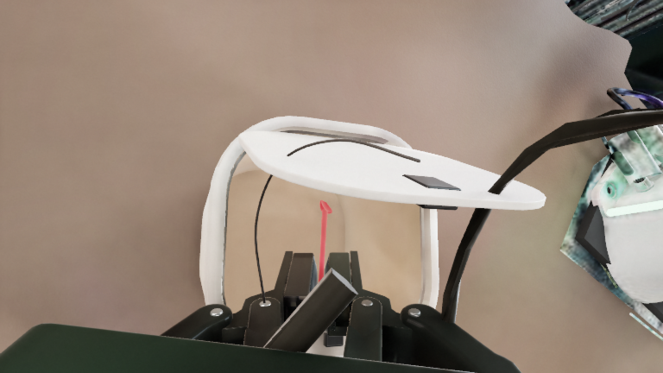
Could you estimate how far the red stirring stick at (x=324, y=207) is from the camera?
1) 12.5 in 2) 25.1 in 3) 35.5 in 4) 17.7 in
1
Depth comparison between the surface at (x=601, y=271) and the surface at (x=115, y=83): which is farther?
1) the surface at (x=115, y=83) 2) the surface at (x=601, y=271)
2
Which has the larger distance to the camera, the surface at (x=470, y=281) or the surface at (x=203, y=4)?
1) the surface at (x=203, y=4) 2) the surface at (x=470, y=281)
2
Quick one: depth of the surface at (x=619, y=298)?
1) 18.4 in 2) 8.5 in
1
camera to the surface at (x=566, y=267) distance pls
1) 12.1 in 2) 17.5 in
2
